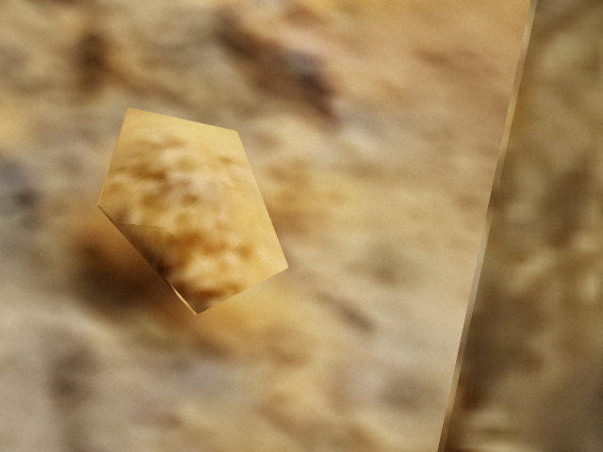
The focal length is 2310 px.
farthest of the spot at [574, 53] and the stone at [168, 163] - The stone at [168, 163]
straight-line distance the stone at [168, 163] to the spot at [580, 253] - 12.7 cm
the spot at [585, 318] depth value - 48.8 cm
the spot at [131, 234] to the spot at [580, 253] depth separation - 7.6 cm
